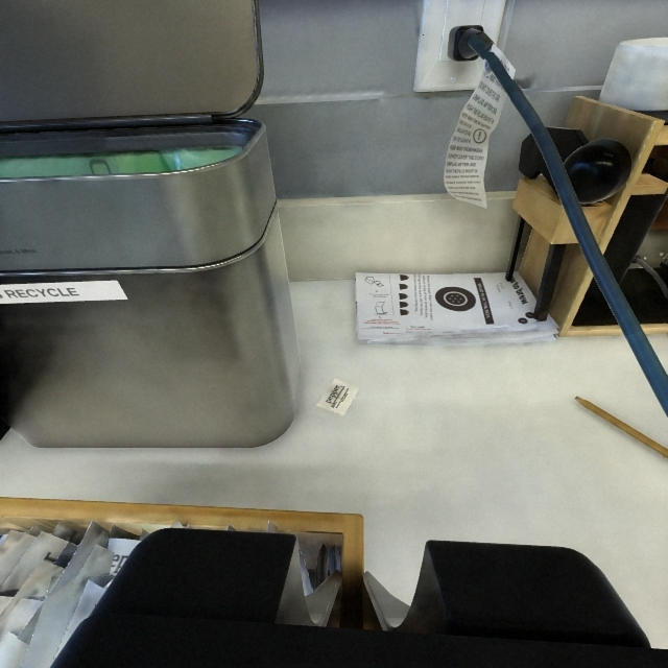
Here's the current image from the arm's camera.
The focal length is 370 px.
Question: What depth would a depth sensor at the camera report for the pepper packet at pixel (339, 394) (cm)? A rough figure will do.
Answer: 34

Question: The pepper packet at pixel (339, 394), left of the hand or right of it?
Answer: left

Question: Tell me how far the end effector's fingertips are from the power cable at pixel (630, 325). In cm, please. A rough figure will do.
Answer: 18

